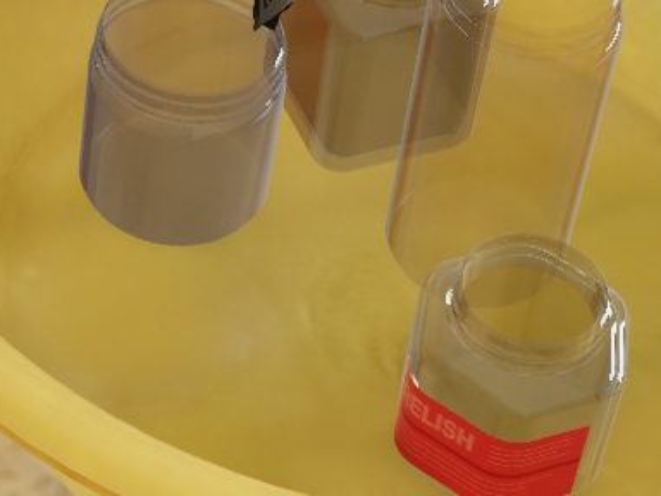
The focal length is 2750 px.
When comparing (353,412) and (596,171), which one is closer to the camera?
(353,412)

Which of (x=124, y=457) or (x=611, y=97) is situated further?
(x=611, y=97)

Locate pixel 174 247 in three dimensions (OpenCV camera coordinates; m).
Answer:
(-0.062, 0.000, 1.099)

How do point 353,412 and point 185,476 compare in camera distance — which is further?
point 353,412

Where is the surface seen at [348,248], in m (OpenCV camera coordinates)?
(0.007, 0.000, 1.109)

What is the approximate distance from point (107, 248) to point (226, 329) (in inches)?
2.42

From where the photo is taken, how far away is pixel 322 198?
44.33 inches

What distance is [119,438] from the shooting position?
85.2 cm

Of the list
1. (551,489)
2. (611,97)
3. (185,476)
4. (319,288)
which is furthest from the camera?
(611,97)

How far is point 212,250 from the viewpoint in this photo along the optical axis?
3.608ft

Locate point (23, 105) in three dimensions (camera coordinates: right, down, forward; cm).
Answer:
(-12.5, -5.8, 111.5)

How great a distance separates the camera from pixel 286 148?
3.751 ft

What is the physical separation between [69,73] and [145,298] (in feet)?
0.38

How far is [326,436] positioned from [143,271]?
10.6 cm

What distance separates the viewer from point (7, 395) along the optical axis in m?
0.86

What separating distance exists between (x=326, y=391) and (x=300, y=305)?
4.5 centimetres

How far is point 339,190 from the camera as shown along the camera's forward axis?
3.709ft

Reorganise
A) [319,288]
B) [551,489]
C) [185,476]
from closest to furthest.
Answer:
[185,476] → [551,489] → [319,288]

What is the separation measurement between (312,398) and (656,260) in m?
0.17

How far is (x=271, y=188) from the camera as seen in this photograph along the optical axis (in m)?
1.13

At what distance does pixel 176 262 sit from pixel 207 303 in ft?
0.08

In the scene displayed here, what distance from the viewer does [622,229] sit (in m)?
1.13

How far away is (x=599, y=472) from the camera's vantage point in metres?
1.04
